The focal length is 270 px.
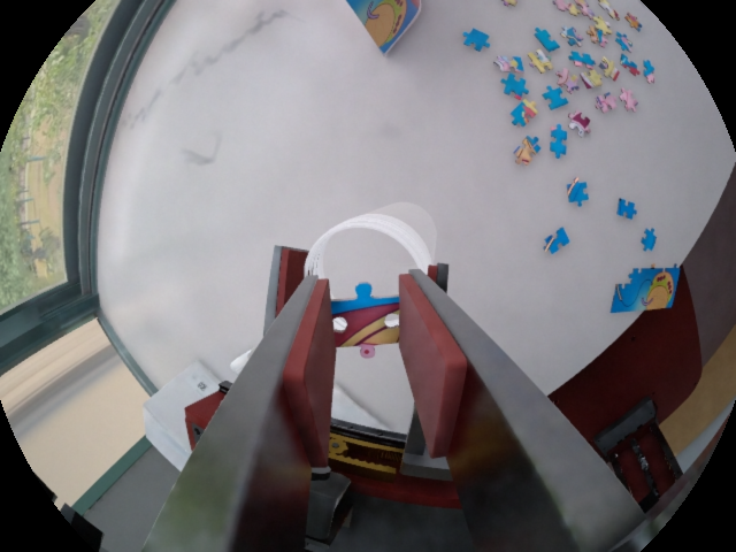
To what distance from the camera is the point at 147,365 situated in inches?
18.09

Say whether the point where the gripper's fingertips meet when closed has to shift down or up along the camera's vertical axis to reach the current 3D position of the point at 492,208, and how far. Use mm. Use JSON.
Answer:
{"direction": "up", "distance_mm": 64}

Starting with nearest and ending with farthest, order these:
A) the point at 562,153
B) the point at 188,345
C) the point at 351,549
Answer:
the point at 351,549
the point at 562,153
the point at 188,345

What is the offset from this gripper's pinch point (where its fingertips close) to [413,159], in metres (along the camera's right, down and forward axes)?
(0.036, -0.102, 0.119)

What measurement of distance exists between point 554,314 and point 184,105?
46.6cm

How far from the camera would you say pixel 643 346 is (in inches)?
11.93

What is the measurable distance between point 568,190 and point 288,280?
214mm

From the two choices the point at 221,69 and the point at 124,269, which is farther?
the point at 124,269

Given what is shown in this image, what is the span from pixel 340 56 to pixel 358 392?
1.121ft

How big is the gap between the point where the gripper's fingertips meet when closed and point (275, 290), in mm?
40

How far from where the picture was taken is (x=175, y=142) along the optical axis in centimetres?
24.6

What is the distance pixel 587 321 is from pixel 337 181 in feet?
0.872

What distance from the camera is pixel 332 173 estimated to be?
0.703 ft

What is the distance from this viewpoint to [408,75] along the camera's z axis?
171mm

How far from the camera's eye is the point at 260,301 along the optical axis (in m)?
0.280

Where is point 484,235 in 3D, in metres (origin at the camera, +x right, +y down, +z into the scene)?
(0.093, -0.033, 0.198)

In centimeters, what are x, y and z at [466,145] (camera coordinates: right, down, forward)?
(7.6, -10.0, 18.0)

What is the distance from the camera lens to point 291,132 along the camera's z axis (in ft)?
0.691

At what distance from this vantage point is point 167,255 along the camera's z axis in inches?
12.13

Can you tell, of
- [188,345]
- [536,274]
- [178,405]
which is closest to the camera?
[536,274]

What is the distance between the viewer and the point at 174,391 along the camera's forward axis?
0.293 m

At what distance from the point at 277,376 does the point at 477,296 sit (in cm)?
21.3

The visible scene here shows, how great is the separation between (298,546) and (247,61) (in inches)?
13.04

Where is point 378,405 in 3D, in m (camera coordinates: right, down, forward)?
(0.013, 0.150, 0.285)

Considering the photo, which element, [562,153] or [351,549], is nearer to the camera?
[351,549]

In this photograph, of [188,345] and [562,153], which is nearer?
[562,153]

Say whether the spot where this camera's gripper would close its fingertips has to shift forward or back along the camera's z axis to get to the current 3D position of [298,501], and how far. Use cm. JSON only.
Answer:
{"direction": "back", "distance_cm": 4.8}
